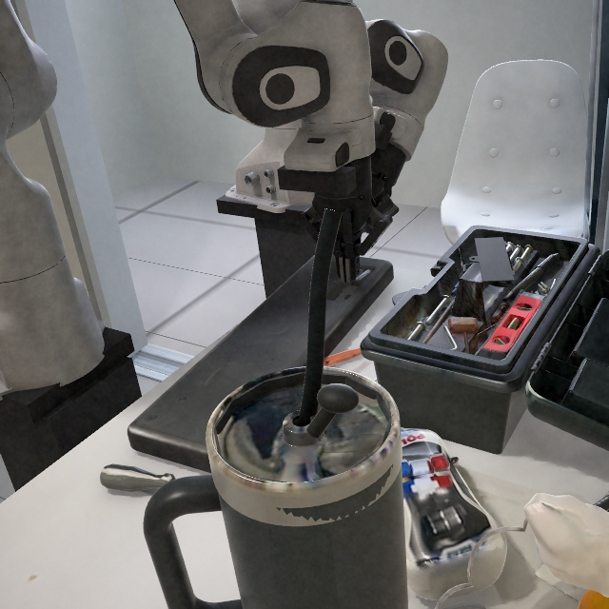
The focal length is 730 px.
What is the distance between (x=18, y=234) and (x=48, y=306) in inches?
3.71

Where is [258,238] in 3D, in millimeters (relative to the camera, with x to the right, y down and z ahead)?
(-88, -125, 1391)

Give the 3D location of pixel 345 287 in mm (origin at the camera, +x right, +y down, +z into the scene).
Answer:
(58, -23, 1032)

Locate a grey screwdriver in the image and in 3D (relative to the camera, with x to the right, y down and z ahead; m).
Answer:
[117, 473], at (-0.184, 0.166, 0.723)

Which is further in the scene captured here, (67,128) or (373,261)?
(67,128)

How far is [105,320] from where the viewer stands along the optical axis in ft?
7.894

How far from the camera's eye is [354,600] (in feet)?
1.236

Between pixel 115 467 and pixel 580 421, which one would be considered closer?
pixel 580 421

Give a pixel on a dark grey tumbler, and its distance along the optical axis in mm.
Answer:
[344,551], 358 mm

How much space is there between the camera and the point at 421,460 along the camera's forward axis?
0.626 m

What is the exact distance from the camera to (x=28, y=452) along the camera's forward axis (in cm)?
93.5

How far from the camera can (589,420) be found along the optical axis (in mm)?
625

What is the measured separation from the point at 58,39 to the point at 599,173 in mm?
1479

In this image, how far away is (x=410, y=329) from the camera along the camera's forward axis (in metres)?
0.787

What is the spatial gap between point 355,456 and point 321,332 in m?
0.064

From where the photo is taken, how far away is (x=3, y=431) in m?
0.946

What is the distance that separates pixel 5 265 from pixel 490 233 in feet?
1.904

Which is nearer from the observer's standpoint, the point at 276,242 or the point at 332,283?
the point at 332,283

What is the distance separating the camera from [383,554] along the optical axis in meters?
0.376
